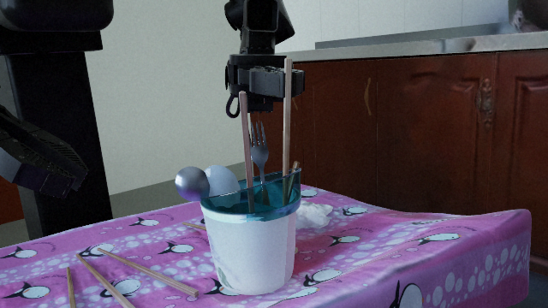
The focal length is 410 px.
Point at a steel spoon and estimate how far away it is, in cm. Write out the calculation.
Location: (188, 178)
Endpoints: (186, 166), (197, 200)
Apparent size = √((197 - 186)² + (200 - 166)²) = 36 px
Actual size ≈ 4.3 cm
Distance = focal length × actual size / apparent size = 410 × 4.3 / 36 = 49.0 cm
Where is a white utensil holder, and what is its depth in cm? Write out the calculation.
Location: (246, 225)
Endpoints: (209, 246), (295, 227)
Apparent size = √((295 - 209)² + (246 - 227)²) = 88 px
Actual size ≈ 10.6 cm
Distance = focal length × actual size / apparent size = 410 × 10.6 / 88 = 49.4 cm
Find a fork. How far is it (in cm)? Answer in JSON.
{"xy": [259, 151], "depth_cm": 56.5}
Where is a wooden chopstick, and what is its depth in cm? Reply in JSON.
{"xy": [286, 114], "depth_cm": 46.6}
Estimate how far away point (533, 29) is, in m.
1.310
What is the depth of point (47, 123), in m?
0.847
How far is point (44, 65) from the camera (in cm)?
83.1
